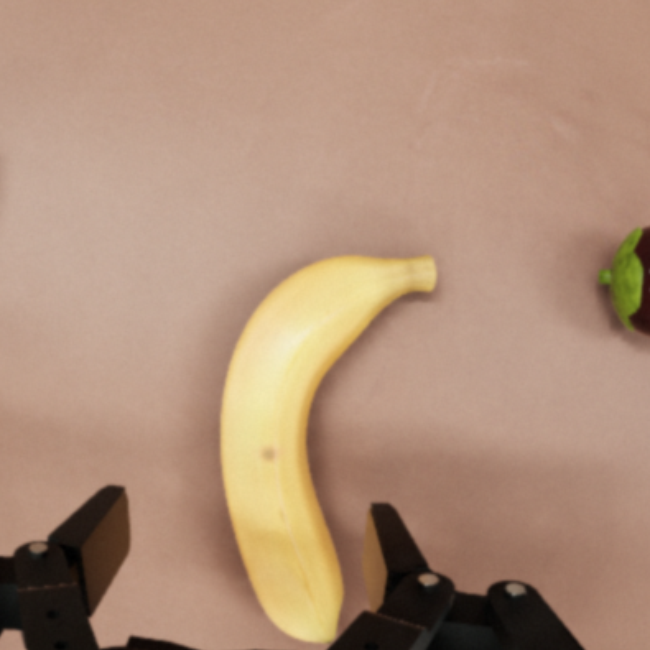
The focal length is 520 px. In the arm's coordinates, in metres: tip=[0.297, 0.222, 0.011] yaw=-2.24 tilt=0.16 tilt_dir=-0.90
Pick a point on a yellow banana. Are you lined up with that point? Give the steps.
Yellow banana: at (275, 519)
Spot straight below the gripper: (255, 474)
Offset right in the picture ~ 0.009 m
Offset up in the picture ~ -0.020 m
Picture right, in the arm's axes = (cos(yaw), sin(yaw)) = (cos(-2.24), sin(-2.24)) = (-0.620, -0.784)
Picture up, in the arm's axes = (-sin(yaw), cos(yaw)) = (0.784, -0.620)
Move = offset right * picture right + offset up * picture up = 0.009 * (-0.620, -0.784) + (-0.020) * (0.784, -0.620) = (-0.021, 0.005) m
Target = tip + move = (0.297, 0.222) + (-0.021, 0.005) = (0.276, 0.227) m
Distance to move = sqrt((-0.021)**2 + 0.005**2) = 0.022 m
Lined up (within 0.02 m)? 0.022 >= 0.02, so no
